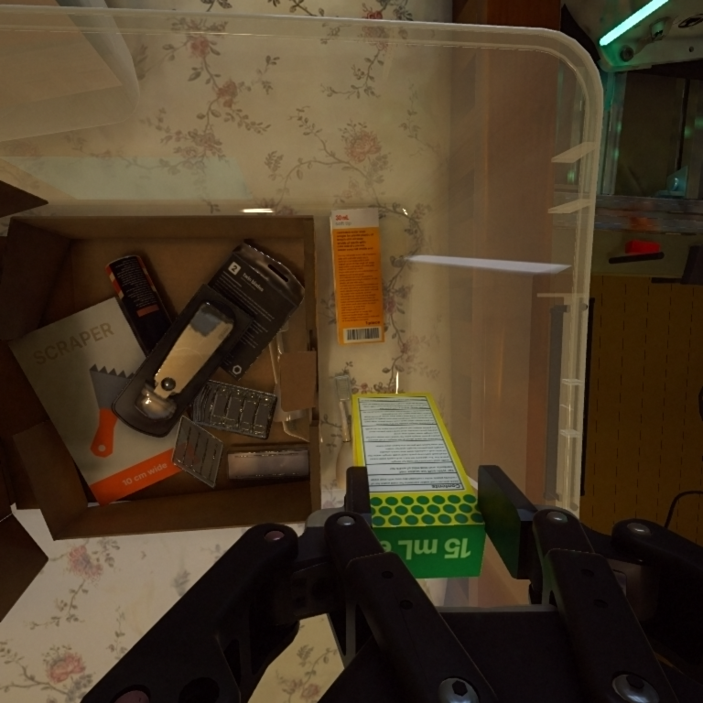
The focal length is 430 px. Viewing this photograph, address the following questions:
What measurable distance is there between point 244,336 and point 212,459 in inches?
5.23

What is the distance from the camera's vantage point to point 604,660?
67 millimetres

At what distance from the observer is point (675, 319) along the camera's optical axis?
1.405 m

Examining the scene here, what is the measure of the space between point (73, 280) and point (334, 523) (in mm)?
461

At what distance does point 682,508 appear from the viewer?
1499 mm

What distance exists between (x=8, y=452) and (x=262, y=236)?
34.5cm

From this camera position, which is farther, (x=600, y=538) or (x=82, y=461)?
(x=82, y=461)

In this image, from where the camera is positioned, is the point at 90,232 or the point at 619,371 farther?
the point at 619,371

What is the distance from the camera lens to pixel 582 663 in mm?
68

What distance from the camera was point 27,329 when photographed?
16.84 inches

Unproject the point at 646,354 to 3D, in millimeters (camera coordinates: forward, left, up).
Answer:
(1407, -955, -10)

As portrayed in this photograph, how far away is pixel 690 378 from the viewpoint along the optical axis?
4.722 ft

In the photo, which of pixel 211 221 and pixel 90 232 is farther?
pixel 90 232

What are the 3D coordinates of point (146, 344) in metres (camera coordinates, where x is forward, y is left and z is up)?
(0.435, 0.206, 0.007)

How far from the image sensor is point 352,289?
0.443 meters

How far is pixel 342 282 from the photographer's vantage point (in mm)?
442

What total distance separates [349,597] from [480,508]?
0.083 m
